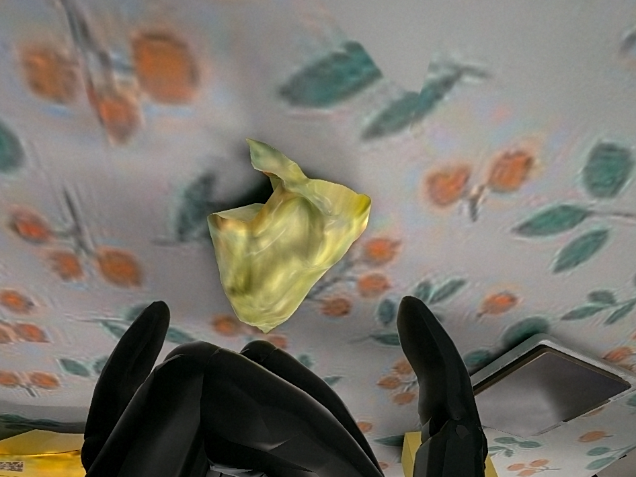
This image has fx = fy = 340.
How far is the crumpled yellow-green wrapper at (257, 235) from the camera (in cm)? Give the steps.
Physical span: about 6.1 cm
Edge pixels: (215, 213), (326, 270)
Apparent span = sqrt((326 - 215)^2 + (270 - 213)^2) = 125 px
Depth = focal length * physical span / apparent span = 340 * 6.1 / 125 = 16.6 cm
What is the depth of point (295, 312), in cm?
23.3
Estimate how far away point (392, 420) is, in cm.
32.6
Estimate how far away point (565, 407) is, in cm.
27.7
